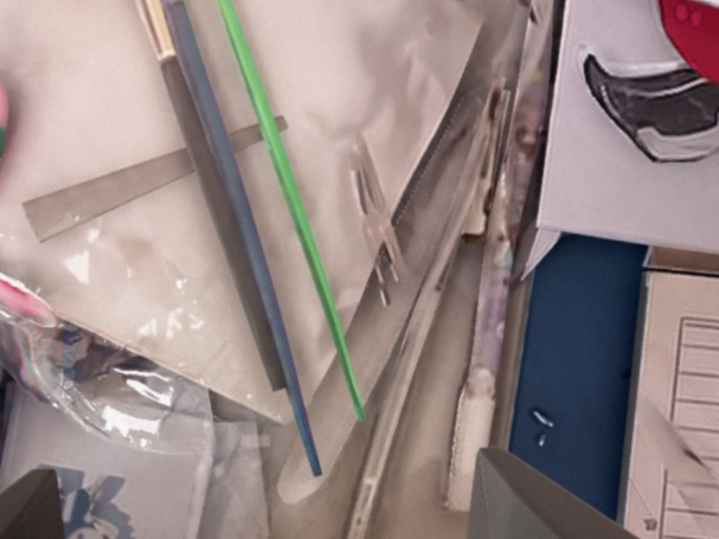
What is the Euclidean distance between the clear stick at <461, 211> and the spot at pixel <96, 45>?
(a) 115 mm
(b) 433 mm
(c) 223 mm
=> a
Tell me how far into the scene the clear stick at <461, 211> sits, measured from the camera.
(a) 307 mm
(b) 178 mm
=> a
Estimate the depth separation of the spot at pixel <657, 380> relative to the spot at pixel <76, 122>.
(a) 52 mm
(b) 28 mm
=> a
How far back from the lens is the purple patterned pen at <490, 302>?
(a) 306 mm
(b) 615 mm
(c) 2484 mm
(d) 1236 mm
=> a
